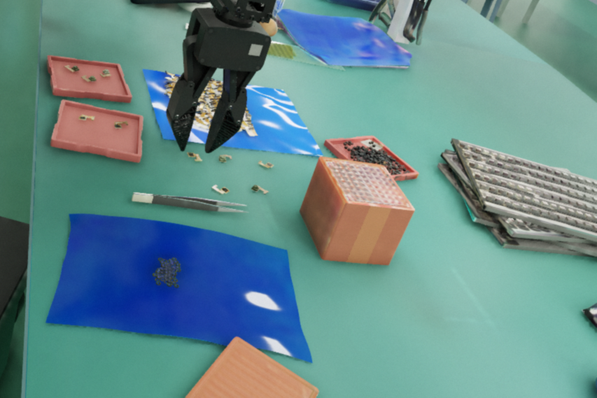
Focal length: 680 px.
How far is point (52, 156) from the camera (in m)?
0.74
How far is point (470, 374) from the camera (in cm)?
63.3
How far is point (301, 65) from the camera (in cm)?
120.9
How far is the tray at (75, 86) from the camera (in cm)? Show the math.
Real size ≈ 10.1 cm
Edge pixels: (50, 75), (125, 83)
Apparent size = √((125 - 50)² + (83 - 75)²) = 75 px
Depth = focal length × real size / apparent size = 680 × 10.1 / 75 = 91.6 cm
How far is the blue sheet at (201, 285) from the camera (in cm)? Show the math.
Real size ≈ 22.1 cm
Edge pixels: (62, 265), (296, 300)
Apparent size = √((296 - 62)² + (300 - 265)²) = 237 px
Depth = focal length × real size / apparent size = 680 × 22.1 / 237 = 63.4 cm
